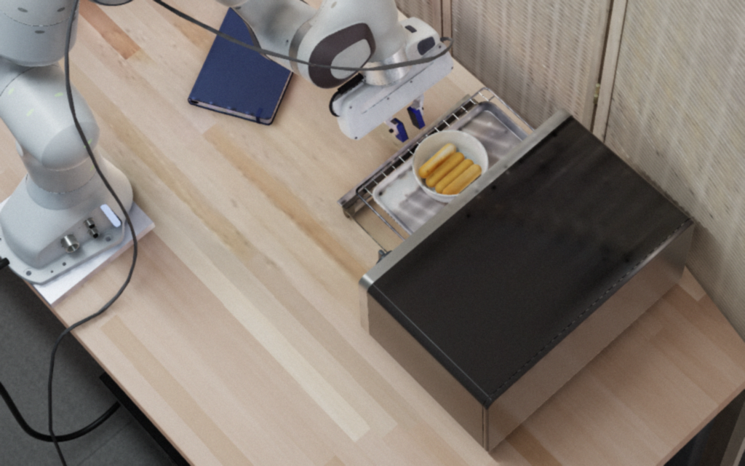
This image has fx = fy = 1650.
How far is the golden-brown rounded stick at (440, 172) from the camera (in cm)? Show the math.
True span ≈ 7.3 cm
Endpoints: (427, 185), (462, 153)
Span in the image = √((462 - 427)² + (185 - 153)²) = 47 px
Distance from the camera = focal length × true span / span in the image = 1650 × 7.3 / 47 = 256.3 cm
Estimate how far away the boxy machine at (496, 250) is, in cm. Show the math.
True span ≈ 43.6 cm
Endpoints: (386, 350), (610, 148)
Span in the image = √((610 - 386)² + (350 - 148)²) = 302 px
Distance from the camera = focal length × true span / span in the image = 1650 × 43.6 / 302 = 238.2 cm
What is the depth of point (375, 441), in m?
2.429
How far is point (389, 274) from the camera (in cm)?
230.7
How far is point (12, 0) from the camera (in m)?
2.115
